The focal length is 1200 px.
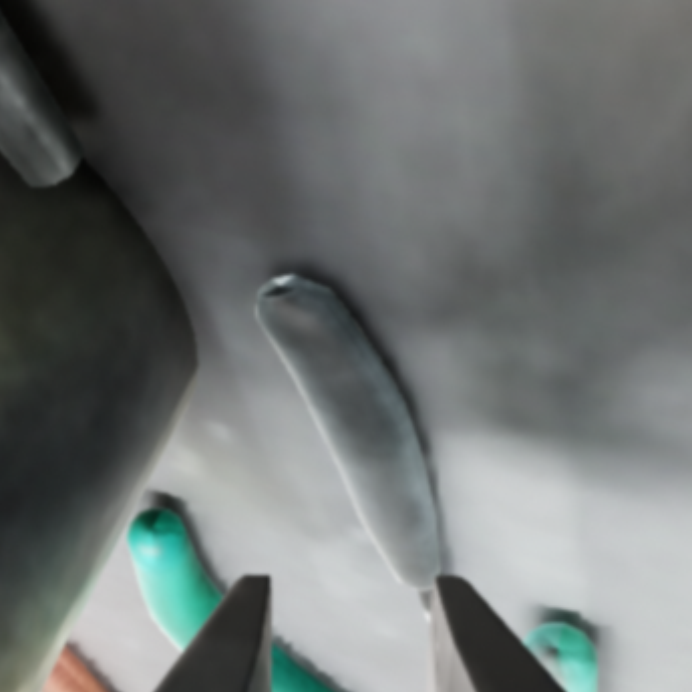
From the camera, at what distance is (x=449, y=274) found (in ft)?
0.35

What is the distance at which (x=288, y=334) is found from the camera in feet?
0.38

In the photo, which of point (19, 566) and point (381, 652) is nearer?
point (19, 566)

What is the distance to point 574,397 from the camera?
11.4cm

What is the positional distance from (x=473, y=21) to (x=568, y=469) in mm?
57

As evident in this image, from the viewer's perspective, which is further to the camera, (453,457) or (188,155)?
(453,457)

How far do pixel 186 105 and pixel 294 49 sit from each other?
14mm

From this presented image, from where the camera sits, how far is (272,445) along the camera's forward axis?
14.8cm

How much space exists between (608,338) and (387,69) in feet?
0.10

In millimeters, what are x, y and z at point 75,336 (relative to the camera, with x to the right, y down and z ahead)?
(-25, -1, 112)

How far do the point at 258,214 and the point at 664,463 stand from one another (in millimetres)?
46

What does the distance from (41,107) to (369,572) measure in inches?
3.56

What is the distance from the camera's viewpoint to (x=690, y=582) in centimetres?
13.5

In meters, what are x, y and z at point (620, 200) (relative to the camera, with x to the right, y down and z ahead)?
(0.021, -0.011, 0.091)

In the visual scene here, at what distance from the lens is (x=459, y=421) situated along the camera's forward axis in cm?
12.6

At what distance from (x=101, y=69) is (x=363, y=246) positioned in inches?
1.08

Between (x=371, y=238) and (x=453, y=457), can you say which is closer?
(x=371, y=238)

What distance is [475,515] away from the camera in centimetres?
14.2

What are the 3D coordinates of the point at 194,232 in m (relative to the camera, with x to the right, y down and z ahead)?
(-0.015, -0.011, 0.117)

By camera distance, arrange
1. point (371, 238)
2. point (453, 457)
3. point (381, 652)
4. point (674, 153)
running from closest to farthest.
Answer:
point (674, 153)
point (371, 238)
point (453, 457)
point (381, 652)

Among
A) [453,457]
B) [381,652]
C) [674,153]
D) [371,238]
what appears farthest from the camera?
[381,652]

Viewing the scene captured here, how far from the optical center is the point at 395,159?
0.319ft

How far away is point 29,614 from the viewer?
112mm
